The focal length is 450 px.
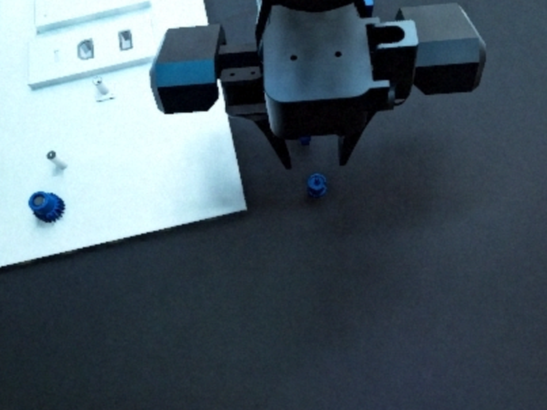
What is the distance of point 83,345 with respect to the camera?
323 millimetres

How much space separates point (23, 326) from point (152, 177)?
0.147m

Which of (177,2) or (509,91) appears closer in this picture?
(509,91)

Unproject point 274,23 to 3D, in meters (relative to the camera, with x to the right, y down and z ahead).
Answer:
(0.001, -0.085, 0.212)

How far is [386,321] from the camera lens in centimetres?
31.2

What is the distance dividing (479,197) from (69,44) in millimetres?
378

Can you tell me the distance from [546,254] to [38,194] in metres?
0.379

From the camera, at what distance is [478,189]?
34.3 centimetres

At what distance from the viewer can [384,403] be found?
0.293m

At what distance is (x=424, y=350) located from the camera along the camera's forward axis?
303 millimetres

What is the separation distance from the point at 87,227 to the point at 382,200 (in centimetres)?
23.1

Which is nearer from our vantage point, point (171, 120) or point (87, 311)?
point (87, 311)

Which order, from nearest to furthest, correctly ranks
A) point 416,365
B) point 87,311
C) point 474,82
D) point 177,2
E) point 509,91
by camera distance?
point 474,82
point 416,365
point 87,311
point 509,91
point 177,2

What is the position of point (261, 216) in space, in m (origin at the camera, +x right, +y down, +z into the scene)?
(-0.010, 0.009, 0.349)

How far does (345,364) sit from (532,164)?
0.691ft

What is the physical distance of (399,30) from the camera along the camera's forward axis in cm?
19.4

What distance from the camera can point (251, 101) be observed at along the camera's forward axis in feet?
0.882

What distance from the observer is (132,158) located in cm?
37.1

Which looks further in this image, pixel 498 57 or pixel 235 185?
pixel 498 57

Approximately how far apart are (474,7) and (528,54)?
0.066 m

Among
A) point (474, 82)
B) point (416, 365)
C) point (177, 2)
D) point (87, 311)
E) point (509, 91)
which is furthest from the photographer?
point (177, 2)

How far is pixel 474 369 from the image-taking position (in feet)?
0.970

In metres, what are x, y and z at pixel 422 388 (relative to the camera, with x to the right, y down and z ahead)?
(0.099, 0.122, 0.294)
